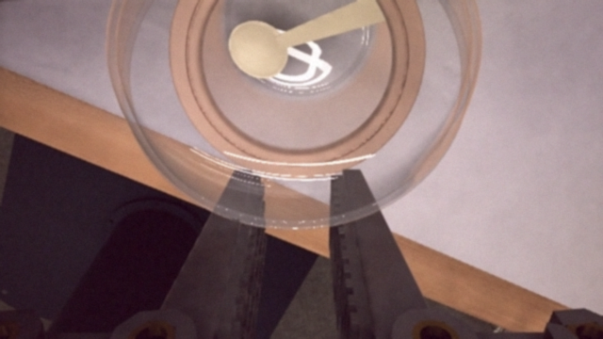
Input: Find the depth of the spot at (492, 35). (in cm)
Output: Approximately 22.7 centimeters
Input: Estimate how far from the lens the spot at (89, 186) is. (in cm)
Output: Approximately 74.0 centimeters
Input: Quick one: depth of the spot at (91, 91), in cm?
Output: Approximately 24.1 centimeters
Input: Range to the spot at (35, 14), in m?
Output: Approximately 0.224 meters
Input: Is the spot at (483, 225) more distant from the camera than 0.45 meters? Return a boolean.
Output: False
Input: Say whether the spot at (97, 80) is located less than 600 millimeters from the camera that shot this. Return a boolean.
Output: True
